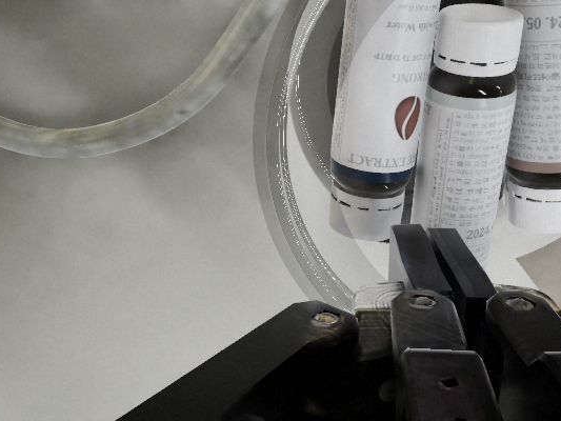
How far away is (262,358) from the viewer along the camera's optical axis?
11.0 centimetres

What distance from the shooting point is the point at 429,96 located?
18.8 centimetres

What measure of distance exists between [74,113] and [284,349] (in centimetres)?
14.9

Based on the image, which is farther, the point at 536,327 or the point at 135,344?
the point at 135,344

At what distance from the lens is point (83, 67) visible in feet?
0.745

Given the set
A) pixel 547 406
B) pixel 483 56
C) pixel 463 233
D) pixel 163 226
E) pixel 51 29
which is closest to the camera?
pixel 547 406

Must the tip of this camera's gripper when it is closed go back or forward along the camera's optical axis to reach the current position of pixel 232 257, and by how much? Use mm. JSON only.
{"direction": "forward", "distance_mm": 80}

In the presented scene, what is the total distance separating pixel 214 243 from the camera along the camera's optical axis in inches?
9.88

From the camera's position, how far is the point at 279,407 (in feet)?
0.397

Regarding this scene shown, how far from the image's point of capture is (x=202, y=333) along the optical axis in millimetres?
264

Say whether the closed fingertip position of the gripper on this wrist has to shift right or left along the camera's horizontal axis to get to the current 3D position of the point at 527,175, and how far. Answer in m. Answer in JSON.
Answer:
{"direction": "right", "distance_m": 0.034}

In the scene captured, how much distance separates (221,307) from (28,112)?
96mm

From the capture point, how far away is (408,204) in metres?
0.219

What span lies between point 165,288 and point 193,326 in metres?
0.019

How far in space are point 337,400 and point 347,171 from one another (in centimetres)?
8.4

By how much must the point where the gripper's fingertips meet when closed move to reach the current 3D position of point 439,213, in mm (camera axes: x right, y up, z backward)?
(10, 12, -25)

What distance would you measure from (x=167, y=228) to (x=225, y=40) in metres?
0.090

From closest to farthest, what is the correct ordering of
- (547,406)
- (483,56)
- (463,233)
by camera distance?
(547,406), (483,56), (463,233)

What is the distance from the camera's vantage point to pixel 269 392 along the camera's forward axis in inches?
4.16

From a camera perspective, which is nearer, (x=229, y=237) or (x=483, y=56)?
(x=483, y=56)

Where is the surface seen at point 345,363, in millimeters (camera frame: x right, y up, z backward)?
(11, -26, -119)

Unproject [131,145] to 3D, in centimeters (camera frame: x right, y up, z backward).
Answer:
(-4.2, 1.8, -19.7)

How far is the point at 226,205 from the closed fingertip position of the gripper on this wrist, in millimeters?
91

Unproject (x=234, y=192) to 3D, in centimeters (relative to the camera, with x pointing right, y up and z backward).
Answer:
(-1.6, 0.6, -24.4)

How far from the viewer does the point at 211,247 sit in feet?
0.825

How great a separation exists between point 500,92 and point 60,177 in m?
0.146

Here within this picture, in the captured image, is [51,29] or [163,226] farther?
[163,226]
